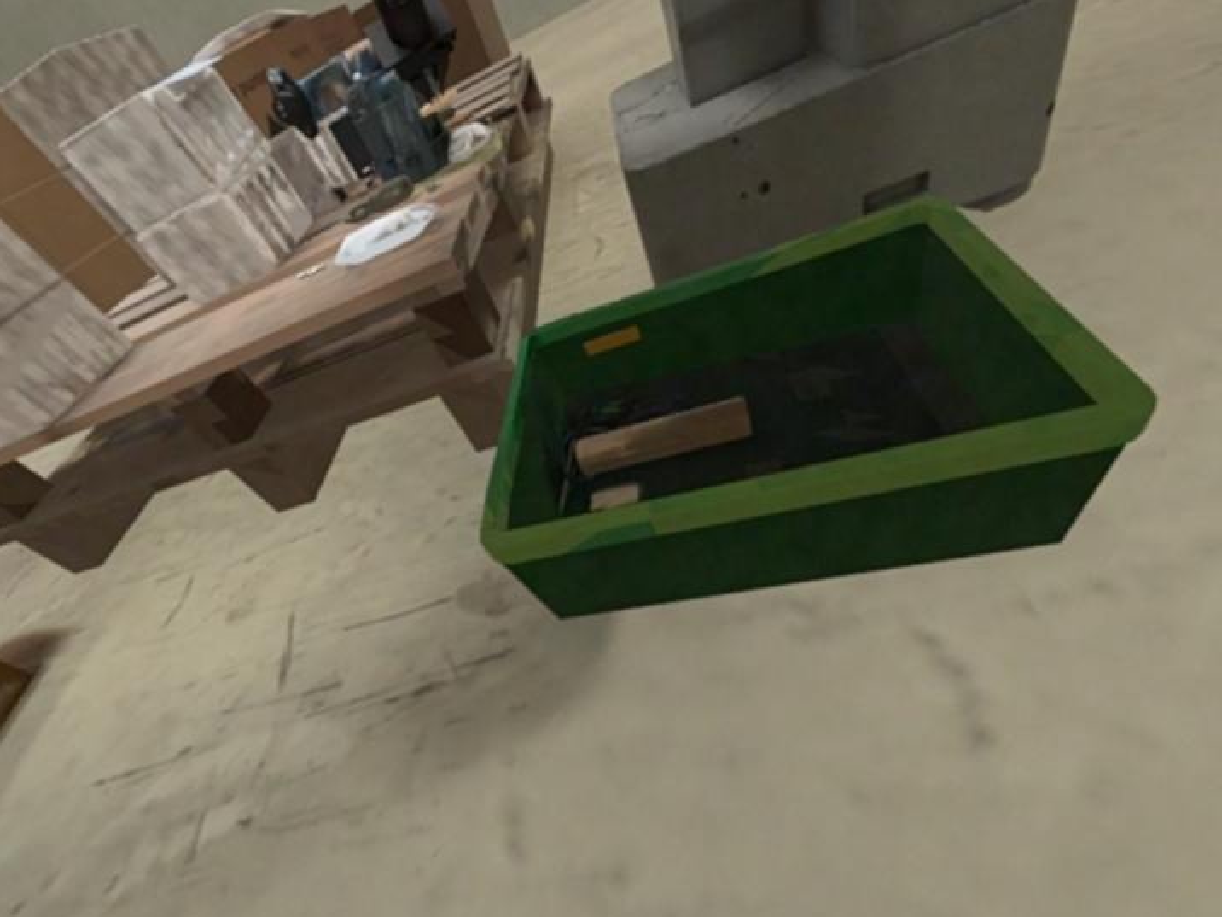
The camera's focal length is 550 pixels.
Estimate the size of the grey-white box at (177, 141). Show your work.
Physical size ≈ 27.0 cm
Edge pixels: (99, 192), (237, 102)
Size in the image = √((237 − 99)² + (192 − 102)²) = 165 px
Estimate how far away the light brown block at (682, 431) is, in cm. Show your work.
Physical size ≈ 18.0 cm
Edge pixels: (577, 458), (747, 415)
Size in the image = √((747 − 577)² + (458 − 415)²) = 175 px
Distance from the camera = focal length × physical size ÷ size in the image = 550 × 18.0 ÷ 175 = 56.6 cm
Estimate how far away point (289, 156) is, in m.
1.003
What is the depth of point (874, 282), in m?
0.609
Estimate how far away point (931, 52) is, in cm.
58.6
